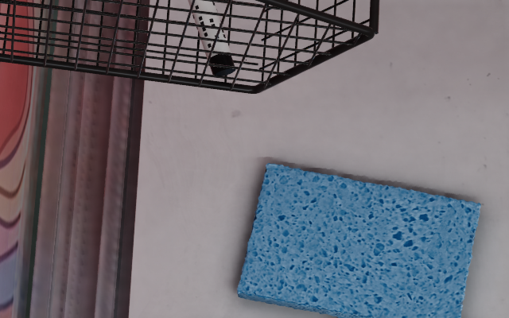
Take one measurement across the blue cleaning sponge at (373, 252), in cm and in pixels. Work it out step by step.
Actual span ≈ 11.8 cm
Endpoints: (252, 230), (469, 271)
Apparent span = √((469 - 252)² + (271 - 230)²) = 221 px
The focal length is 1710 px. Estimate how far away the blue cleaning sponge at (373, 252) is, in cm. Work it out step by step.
Depth = focal length × actual span / apparent span = 1710 × 11.8 / 221 = 91.3 cm
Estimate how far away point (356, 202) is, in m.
0.926
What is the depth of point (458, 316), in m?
0.907
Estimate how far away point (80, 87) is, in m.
1.025
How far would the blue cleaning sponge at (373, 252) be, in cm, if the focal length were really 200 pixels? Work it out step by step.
Depth = focal length × actual span / apparent span = 200 × 11.8 / 221 = 10.7 cm
